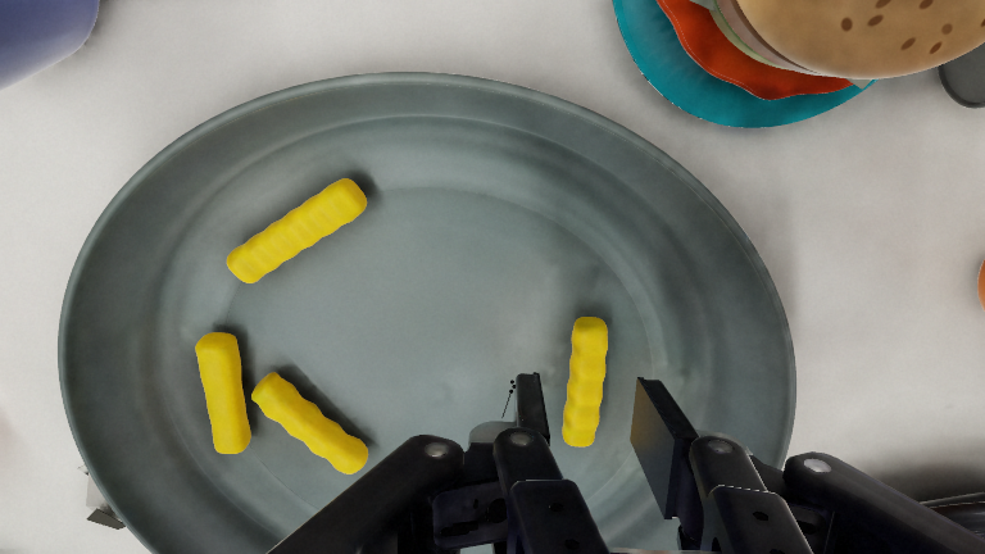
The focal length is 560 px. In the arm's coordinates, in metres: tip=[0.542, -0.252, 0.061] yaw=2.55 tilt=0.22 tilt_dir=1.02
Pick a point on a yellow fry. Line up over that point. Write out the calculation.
Yellow fry: at (580, 413)
Where the gripper would land: (568, 328)
Error right in the picture: about 0.005 m
Error up in the picture: about -0.029 m
Picture right, in the arm's axes = (cos(yaw), sin(yaw)) = (cos(2.55), sin(2.55)) = (-0.830, 0.558)
Picture up, in the arm's axes = (-sin(yaw), cos(yaw)) = (-0.558, -0.830)
Move = error right * picture right + error up * picture up = 0.005 * (-0.830, 0.558) + (-0.029) * (-0.558, -0.830) = (0.012, 0.027) m
New position = tip + move = (0.542, -0.252) + (0.012, 0.027) = (0.554, -0.225) m
Distance to move = sqrt(0.012^2 + 0.027^2) = 0.030 m
Lined up already (within 0.02 m)? 0.030 >= 0.02, so no
